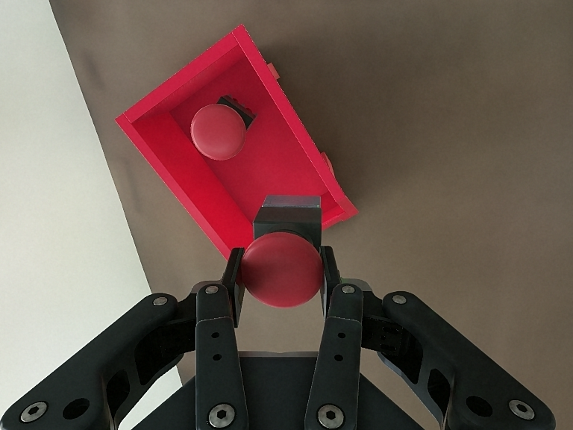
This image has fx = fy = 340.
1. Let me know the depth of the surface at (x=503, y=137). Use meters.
Somewhere near 0.313 meters.
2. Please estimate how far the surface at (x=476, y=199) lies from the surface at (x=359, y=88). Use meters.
Roughly 0.162 meters.
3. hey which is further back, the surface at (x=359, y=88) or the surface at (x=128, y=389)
I think the surface at (x=359, y=88).
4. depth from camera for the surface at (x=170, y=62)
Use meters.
Around 0.294 meters.
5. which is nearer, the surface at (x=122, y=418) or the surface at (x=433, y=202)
Going with the surface at (x=122, y=418).
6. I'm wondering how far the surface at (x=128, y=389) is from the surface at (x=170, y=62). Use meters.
It's about 0.268 meters.
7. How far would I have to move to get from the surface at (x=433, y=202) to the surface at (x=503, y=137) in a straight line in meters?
Roughly 0.084 meters.
